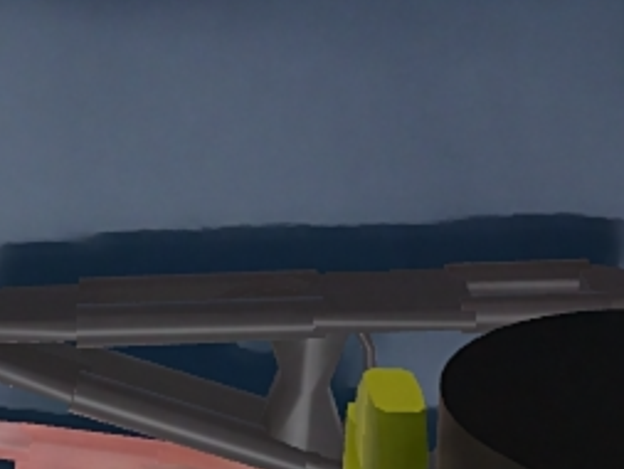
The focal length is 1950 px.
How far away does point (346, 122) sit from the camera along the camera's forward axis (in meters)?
0.22

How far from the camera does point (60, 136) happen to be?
0.21 metres

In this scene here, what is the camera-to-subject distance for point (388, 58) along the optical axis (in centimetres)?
21.4

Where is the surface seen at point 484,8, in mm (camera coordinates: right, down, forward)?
(18, -24, 213)

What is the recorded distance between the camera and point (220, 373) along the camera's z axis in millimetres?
225

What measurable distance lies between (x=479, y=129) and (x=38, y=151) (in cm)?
4.9

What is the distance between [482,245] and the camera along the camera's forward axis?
22.2 cm

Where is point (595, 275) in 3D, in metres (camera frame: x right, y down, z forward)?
(0.031, 0.005, 0.217)

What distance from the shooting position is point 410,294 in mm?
212

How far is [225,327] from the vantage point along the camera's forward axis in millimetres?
207

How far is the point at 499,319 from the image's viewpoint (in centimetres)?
20.9
